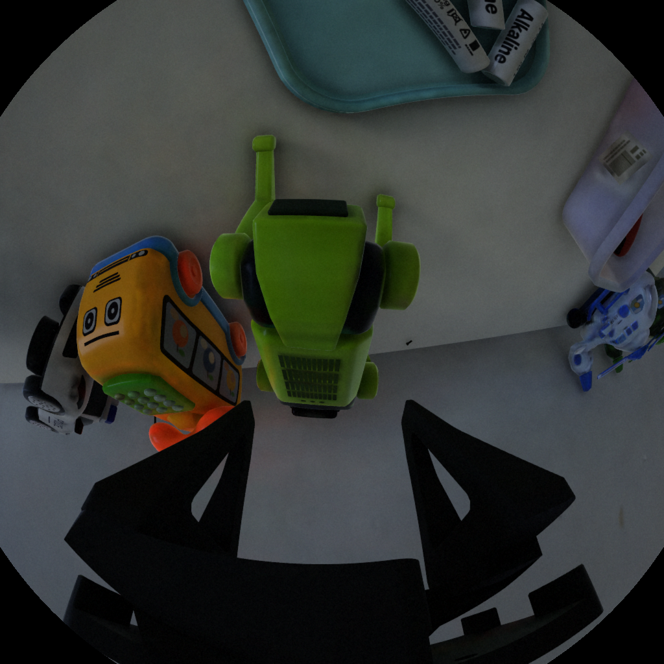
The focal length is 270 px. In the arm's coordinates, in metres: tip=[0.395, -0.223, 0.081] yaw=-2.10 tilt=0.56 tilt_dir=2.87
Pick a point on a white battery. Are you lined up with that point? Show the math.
White battery: pixel (494, 69)
Spot straight below the gripper: (325, 394)
Gap right in the image ≈ 0.077 m
Gap up in the image ≈ 0.126 m
Image right, in the arm's axes = (cos(yaw), sin(yaw)) = (cos(-2.10), sin(-2.10)) = (-0.505, -0.863)
Image up, in the arm's axes = (-sin(yaw), cos(yaw)) = (0.863, -0.505)
Move = gap right × image right + gap up × image up = 0.077 × (-0.505, -0.863) + 0.126 × (0.863, -0.505) = (0.070, -0.130) m
Target = tip + move = (0.395, -0.223) + (0.070, -0.130) = (0.465, -0.353) m
Length of the move = √(0.070² + (-0.130)²) = 0.148 m
Lined up (within 0.02 m)? 0.148 ≥ 0.02, so no
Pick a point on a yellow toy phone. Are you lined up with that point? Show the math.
Yellow toy phone: pixel (159, 321)
Spot straight below the gripper: (325, 394)
Gap right in the image ≈ -0.068 m
Gap up in the image ≈ 0.031 m
Image right, in the arm's axes = (cos(yaw), sin(yaw)) = (cos(-2.10), sin(-2.10)) = (-0.505, -0.863)
Image up, in the arm's axes = (-sin(yaw), cos(yaw)) = (0.863, -0.505)
Move = gap right × image right + gap up × image up = -0.068 × (-0.505, -0.863) + 0.031 × (0.863, -0.505) = (0.061, 0.043) m
Target = tip + move = (0.395, -0.223) + (0.061, 0.043) = (0.456, -0.180) m
Length of the move = √(0.061² + 0.043²) = 0.075 m
Lined up (within 0.02 m)? 0.075 ≥ 0.02, so no
